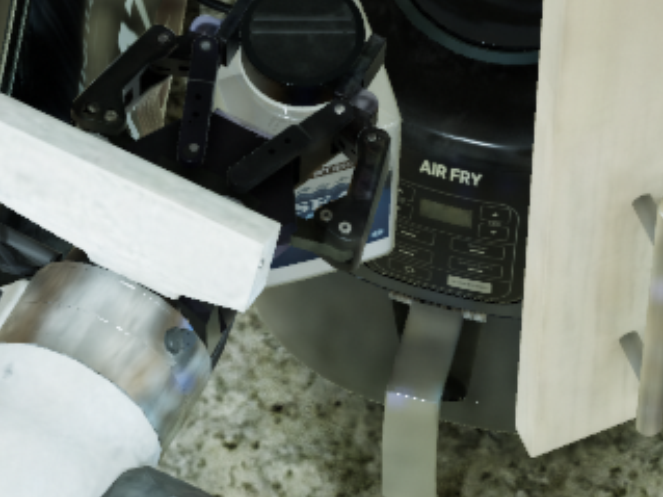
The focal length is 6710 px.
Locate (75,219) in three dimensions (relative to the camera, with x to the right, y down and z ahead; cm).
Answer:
(-10.7, -1.2, 279.6)

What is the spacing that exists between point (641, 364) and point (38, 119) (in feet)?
1.016

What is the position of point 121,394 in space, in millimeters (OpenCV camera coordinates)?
(-88, 61, 2799)

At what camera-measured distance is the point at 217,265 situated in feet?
9.110

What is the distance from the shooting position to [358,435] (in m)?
3.666

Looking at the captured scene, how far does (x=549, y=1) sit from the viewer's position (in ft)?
8.737

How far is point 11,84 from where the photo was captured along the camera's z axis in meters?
3.396

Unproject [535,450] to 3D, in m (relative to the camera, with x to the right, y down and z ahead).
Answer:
(0.091, 0.090, 3.005)

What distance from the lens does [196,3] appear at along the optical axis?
12.435 ft

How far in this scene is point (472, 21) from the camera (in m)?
3.412

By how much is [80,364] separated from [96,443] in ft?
0.111

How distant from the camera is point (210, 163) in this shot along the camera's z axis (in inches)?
113.68

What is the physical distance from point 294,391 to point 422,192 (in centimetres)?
27.8

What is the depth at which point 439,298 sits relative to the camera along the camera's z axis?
11.494 ft

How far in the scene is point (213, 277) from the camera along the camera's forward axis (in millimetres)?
2781
